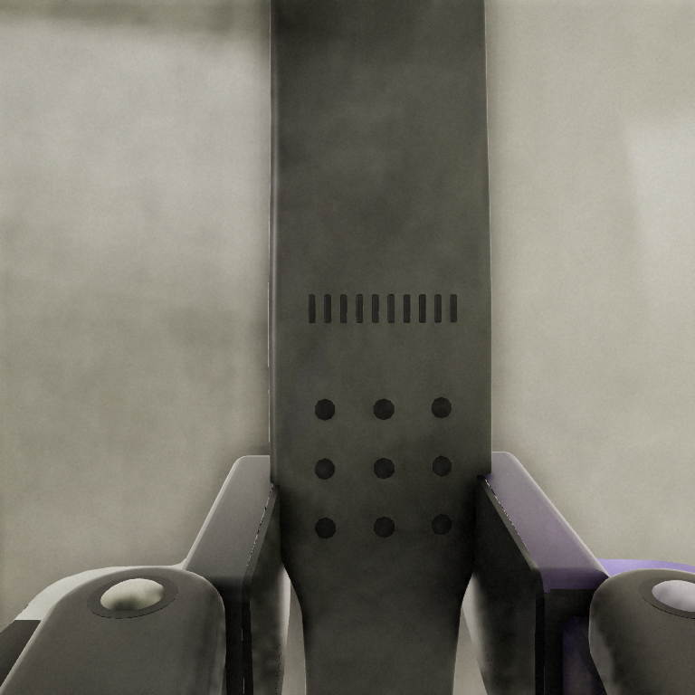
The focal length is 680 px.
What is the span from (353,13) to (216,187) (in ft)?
0.11

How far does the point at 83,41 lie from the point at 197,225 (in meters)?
0.03

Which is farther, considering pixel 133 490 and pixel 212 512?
pixel 133 490

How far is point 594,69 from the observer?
0.10 metres

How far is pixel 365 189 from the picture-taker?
7.6 cm

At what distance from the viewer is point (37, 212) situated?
0.319 ft

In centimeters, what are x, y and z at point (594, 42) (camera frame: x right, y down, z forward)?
(3.7, -4.6, 10.3)

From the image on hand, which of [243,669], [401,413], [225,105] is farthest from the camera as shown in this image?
[225,105]

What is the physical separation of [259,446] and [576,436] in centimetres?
5.1

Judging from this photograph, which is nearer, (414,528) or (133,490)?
(414,528)

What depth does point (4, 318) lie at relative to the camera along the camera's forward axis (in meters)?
0.10

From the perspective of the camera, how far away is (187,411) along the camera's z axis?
0.10m

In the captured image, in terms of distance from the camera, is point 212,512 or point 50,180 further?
point 50,180

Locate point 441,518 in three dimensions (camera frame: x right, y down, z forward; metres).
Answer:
(0.011, 0.020, 0.078)

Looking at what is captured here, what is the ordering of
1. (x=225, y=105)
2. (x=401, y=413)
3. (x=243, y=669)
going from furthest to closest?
(x=225, y=105) → (x=401, y=413) → (x=243, y=669)

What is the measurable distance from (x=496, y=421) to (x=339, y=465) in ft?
0.13

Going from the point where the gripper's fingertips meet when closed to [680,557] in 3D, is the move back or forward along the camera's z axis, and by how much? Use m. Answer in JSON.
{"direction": "forward", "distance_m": 0.024}

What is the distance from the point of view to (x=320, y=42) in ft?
0.25

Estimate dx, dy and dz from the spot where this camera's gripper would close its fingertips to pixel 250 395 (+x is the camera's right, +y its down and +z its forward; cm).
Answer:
(-1.9, -1.8, 1.2)

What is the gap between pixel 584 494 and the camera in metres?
0.11

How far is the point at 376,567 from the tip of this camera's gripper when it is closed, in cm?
1.5

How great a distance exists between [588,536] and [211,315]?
0.07 m

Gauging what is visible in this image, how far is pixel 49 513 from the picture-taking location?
0.10m

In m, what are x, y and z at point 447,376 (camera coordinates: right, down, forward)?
(0.011, 0.003, 0.078)

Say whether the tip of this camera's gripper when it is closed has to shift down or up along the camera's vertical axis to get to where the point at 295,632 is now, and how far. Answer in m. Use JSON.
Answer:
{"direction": "down", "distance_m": 0.021}

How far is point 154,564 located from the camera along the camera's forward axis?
0.11 metres

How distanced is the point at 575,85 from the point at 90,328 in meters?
0.08
